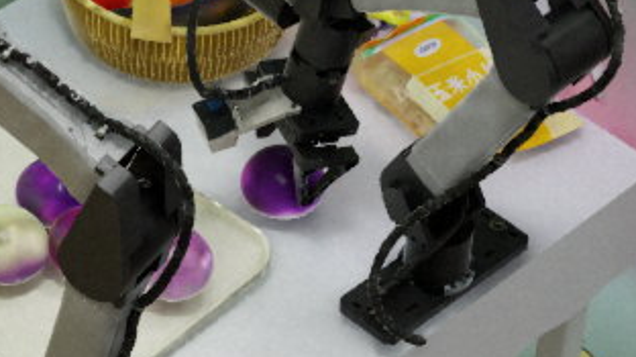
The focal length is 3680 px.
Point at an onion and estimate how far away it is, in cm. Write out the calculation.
Pixel: (15, 231)
Endpoints: (5, 204), (5, 285)
Apparent size = 285 − 204 = 81 px
Real size ≈ 7.6 cm
Distance from the camera = focal length × real size ÷ apparent size = 3680 × 7.6 ÷ 81 = 345.3 cm
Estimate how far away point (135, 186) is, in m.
2.86
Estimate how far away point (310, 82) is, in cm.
339.8
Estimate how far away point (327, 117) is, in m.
3.42
